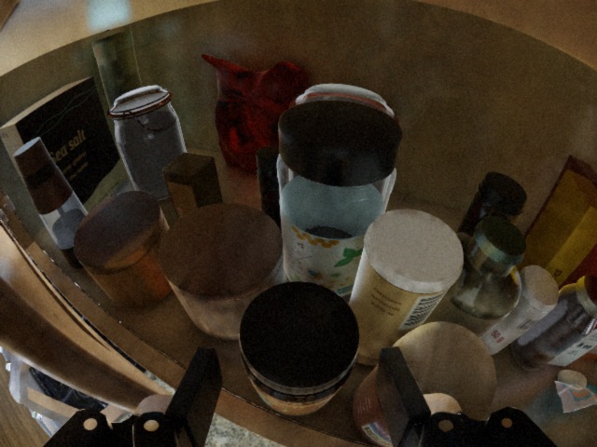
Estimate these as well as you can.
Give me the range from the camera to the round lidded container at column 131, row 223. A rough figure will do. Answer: 20 cm
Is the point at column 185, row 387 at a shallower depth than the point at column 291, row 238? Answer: yes
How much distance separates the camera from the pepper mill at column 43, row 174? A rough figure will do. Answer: 17 cm
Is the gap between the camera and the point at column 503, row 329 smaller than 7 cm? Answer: no
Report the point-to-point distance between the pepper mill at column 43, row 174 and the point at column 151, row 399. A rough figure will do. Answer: 24 cm
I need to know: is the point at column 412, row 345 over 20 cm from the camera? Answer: no
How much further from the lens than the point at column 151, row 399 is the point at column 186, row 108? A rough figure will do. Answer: 31 cm
